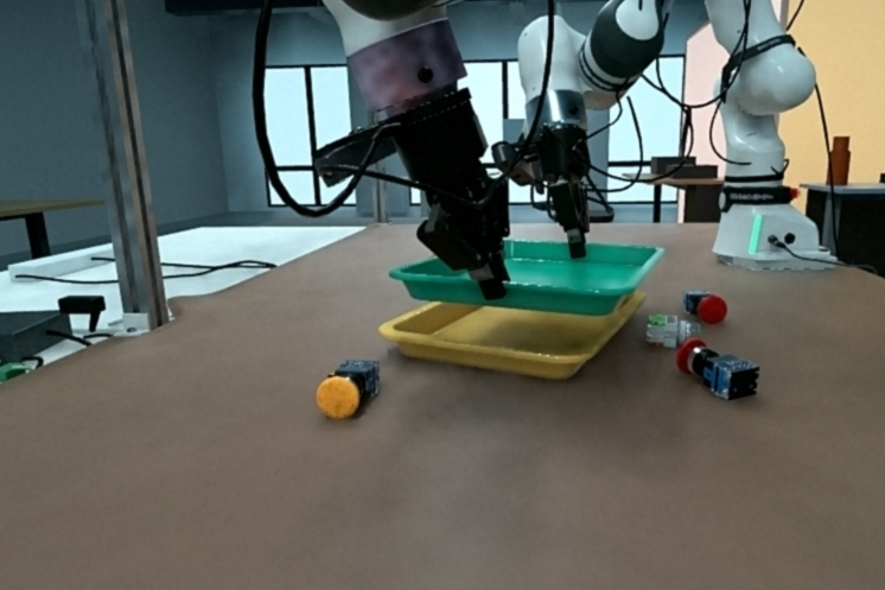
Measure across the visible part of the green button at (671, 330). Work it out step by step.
Physical size: about 6.1 cm
Opposite edges: (647, 329), (699, 333)
Apparent size = sqrt((699 - 647)^2 + (333 - 329)^2) = 52 px
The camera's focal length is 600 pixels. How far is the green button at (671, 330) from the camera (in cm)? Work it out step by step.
Distance from the camera = focal length * physical size / apparent size = 600 * 6.1 / 52 = 70.4 cm
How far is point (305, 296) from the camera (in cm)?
102.3
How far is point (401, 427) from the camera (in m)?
0.53
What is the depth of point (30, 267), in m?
1.20
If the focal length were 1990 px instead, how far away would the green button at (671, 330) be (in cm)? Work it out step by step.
Distance from the camera = focal length * physical size / apparent size = 1990 * 6.1 / 52 = 233.4 cm
